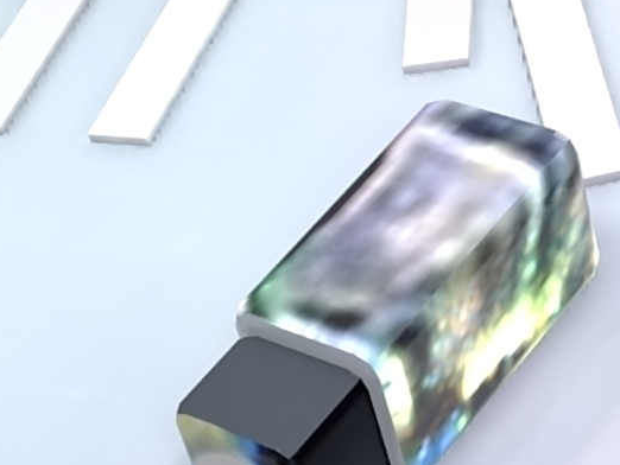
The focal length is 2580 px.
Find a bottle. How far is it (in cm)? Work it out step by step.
Position in the image: (506, 234)
Edge pixels: (346, 188), (526, 355)
Span in pixels = sqrt((526 - 346)**2 + (355 - 188)**2) = 246 px
Real span ~ 5.0 cm
Distance from the camera = focal length * real span / span in pixels = 2580 * 5.0 / 246 = 52.4 cm
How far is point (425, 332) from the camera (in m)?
0.495
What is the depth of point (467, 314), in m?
0.505
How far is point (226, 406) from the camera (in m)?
0.491
